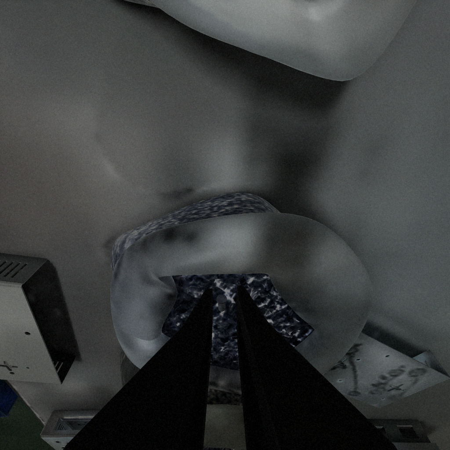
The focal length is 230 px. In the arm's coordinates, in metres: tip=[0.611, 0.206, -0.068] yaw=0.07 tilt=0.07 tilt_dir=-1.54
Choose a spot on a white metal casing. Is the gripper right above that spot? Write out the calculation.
White metal casing: at (30, 363)
Going straight down, the gripper lands at: (224, 283)
Offset right in the picture ≈ -0.168 m
Offset up in the picture ≈ -0.122 m
Picture right, in the arm's axes = (cos(yaw), sin(yaw)) = (cos(0.07), sin(0.07)) = (0.998, 0.070)
Picture up, in the arm's axes = (-sin(yaw), cos(yaw)) = (-0.070, 0.998)
Move = offset right * picture right + offset up * picture up = -0.168 * (0.998, 0.070) + (-0.122) * (-0.070, 0.998) = (-0.159, -0.134) m
New position = tip + move = (0.611, 0.206) + (-0.159, -0.134) = (0.452, 0.072) m
Distance to move = sqrt((-0.159)^2 + (-0.134)^2) = 0.208 m
Lined up (within 0.02 m)? 0.208 >= 0.02, so no
